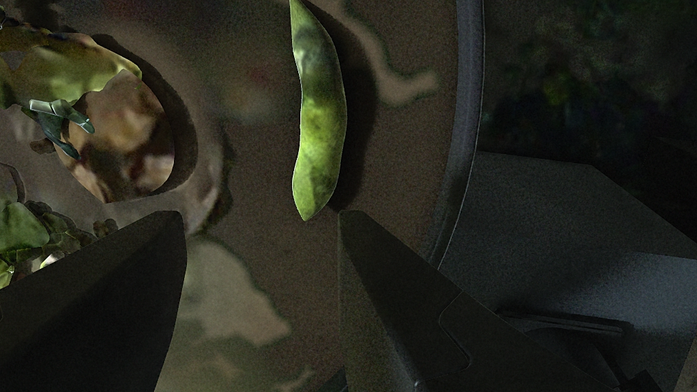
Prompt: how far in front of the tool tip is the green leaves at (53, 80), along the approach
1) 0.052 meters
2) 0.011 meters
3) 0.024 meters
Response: 1)

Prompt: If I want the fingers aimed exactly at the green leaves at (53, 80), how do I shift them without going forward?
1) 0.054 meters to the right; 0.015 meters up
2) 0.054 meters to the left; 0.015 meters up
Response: 2)

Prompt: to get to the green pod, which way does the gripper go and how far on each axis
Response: 0.013 meters to the right; 0.011 meters up; 0.044 meters forward.

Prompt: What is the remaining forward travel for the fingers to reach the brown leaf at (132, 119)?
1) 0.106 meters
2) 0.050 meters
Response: 2)

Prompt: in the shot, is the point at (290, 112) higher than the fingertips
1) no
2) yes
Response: 2)

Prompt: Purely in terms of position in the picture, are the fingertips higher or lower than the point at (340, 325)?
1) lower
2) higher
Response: 2)

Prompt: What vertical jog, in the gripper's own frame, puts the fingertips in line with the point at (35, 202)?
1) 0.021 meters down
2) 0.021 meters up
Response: 1)

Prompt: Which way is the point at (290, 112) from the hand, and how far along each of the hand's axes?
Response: 0.002 meters to the right; 0.006 meters up; 0.054 meters forward.

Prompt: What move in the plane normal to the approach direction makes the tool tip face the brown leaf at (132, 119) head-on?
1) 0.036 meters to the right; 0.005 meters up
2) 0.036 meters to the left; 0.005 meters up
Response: 2)

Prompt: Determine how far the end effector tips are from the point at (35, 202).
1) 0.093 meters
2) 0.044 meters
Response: 1)

